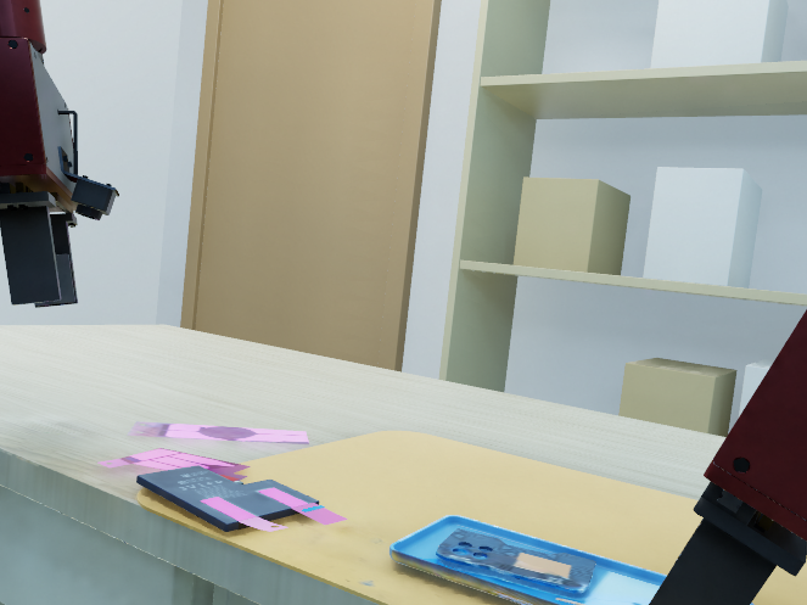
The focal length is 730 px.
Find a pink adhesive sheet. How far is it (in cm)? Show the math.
Pixel: (265, 437)
Opposite edges: (131, 428), (307, 438)
Span in the image = √((307 − 131)² + (438 − 428)²) = 176 px
Physical span ≈ 13.5 cm
Distance from the camera = focal length × physical span ÷ span in the image = 730 × 13.5 ÷ 176 = 56.0 cm
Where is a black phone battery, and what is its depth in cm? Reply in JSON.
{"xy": [237, 513], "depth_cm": 38.9}
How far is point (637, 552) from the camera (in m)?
0.417
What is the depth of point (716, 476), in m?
0.246
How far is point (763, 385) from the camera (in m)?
0.239
